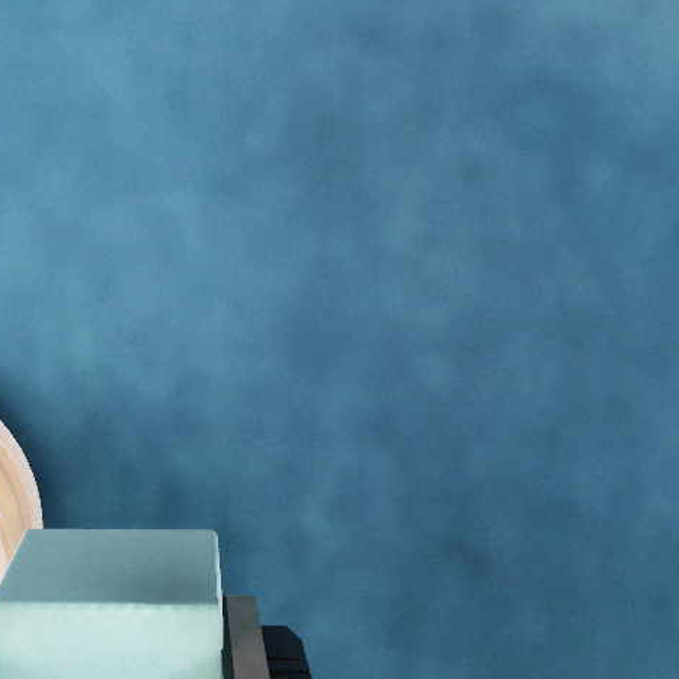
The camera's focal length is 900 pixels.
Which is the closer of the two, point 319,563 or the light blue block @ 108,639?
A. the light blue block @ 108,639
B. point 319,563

A. the light blue block @ 108,639

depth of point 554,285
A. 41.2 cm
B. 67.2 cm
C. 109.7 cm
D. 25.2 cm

D. 25.2 cm

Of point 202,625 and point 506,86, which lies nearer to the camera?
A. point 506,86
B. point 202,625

B. point 202,625

